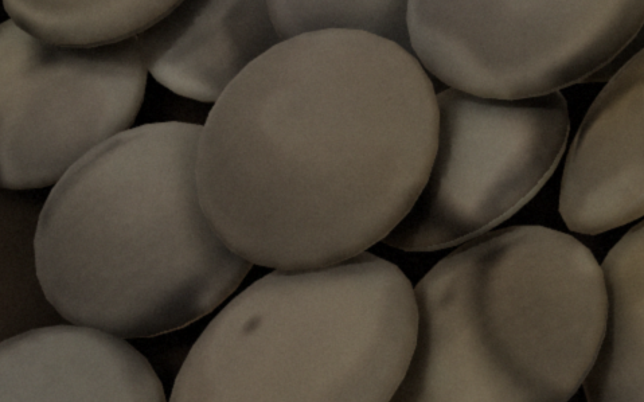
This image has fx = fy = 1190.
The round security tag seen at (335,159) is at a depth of 19 cm.
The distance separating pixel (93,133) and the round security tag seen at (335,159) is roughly 6 cm.
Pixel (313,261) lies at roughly 19 cm from the camera.
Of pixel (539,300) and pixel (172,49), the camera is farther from pixel (172,49).
